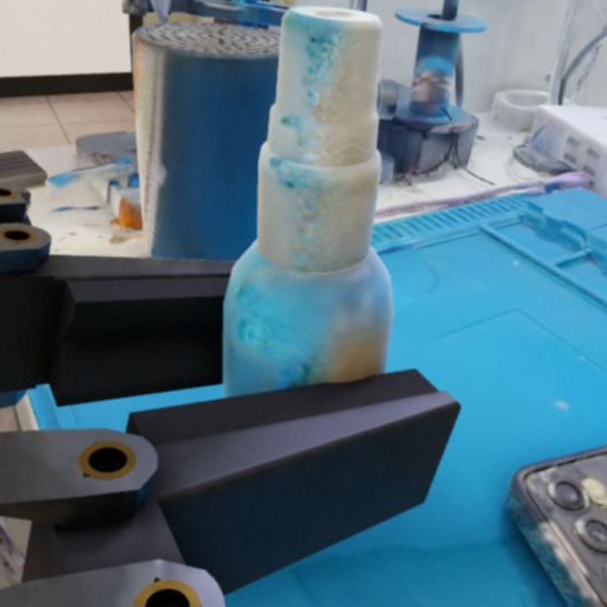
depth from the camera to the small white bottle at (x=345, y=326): 10.9 centimeters
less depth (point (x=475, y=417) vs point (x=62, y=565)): point (x=62, y=565)
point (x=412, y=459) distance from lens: 11.5 centimeters
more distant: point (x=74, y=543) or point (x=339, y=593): point (x=339, y=593)
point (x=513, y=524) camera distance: 18.0 centimeters
